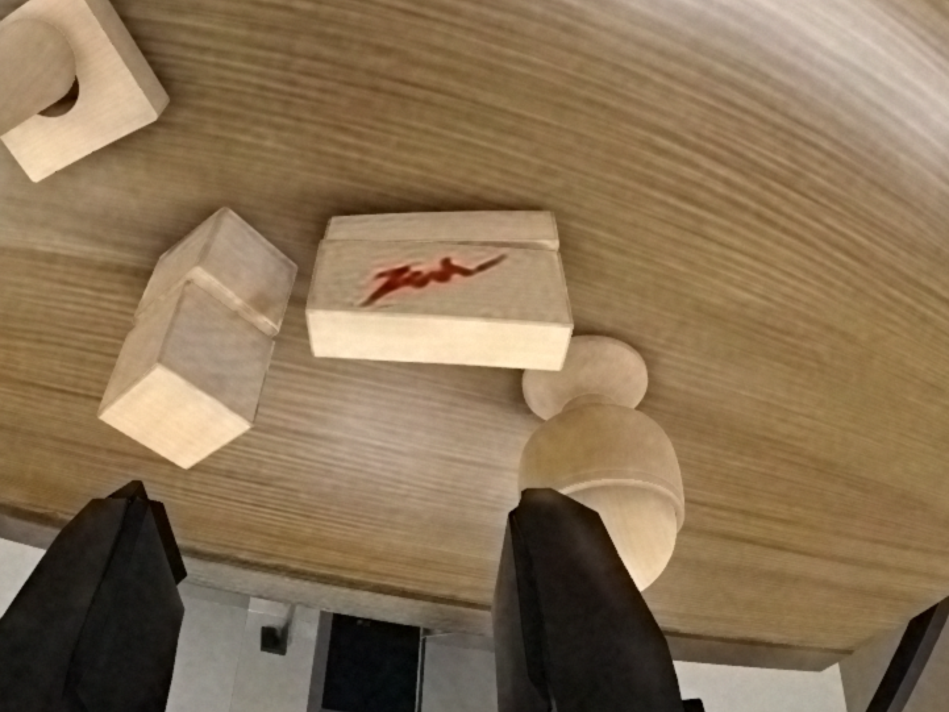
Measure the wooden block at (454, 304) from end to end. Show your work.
Actual size ≈ 6.1 cm
Edges: (308, 296), (571, 311)
Size in pixels = √((571 - 308)² + (311 - 296)²) = 263 px
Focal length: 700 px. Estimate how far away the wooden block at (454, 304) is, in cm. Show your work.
Depth = focal length · actual size / size in pixels = 700 · 6.1 / 263 = 16.2 cm
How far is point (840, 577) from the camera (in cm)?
32.8
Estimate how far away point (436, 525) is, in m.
0.308
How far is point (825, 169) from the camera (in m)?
0.153
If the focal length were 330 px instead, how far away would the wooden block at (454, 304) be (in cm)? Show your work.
Depth = focal length · actual size / size in pixels = 330 · 6.1 / 263 = 7.7 cm
